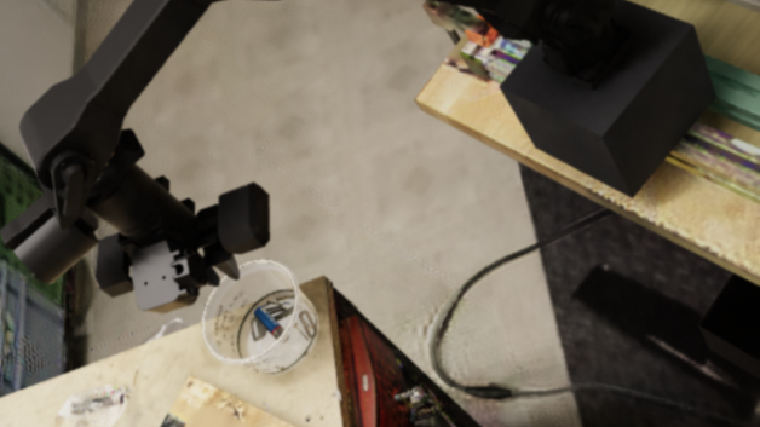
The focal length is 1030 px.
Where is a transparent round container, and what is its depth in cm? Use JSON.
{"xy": [229, 312], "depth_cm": 110.7}
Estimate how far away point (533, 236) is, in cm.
207.0
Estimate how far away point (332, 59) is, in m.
2.561
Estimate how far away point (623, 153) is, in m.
1.044
